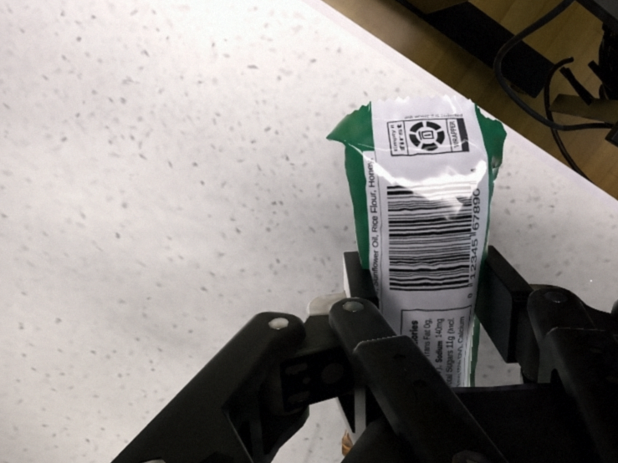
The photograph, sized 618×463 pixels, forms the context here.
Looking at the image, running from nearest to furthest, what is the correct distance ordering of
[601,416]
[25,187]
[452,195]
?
1. [601,416]
2. [452,195]
3. [25,187]

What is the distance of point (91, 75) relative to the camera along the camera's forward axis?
0.24m

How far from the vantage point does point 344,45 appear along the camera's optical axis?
23.3 centimetres

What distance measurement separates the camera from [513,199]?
0.26 metres

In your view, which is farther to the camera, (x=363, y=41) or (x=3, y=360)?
(x=3, y=360)

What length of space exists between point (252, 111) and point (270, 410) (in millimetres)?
156

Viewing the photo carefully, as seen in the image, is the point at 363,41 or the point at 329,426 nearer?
the point at 363,41

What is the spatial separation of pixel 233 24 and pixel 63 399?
0.23 metres

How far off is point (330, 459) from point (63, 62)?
0.26m

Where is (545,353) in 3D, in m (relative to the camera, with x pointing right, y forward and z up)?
(0.049, 0.107, -0.025)

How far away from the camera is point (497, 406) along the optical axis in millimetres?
93

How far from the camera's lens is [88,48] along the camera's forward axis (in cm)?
23.2

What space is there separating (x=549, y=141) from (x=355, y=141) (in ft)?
3.63

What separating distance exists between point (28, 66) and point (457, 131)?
19.6 centimetres

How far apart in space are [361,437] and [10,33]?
0.23m

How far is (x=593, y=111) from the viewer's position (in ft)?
1.40

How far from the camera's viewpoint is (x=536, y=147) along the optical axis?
0.823 feet

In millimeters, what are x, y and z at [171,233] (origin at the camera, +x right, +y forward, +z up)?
(-70, 262, -1)

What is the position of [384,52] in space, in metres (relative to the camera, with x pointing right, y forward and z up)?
(0.034, 0.235, 0.082)

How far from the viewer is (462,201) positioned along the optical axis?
14.5 cm

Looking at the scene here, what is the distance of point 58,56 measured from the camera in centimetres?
23.3

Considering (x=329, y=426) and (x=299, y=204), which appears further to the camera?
(x=329, y=426)

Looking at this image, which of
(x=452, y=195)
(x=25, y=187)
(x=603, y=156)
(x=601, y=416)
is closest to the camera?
(x=601, y=416)
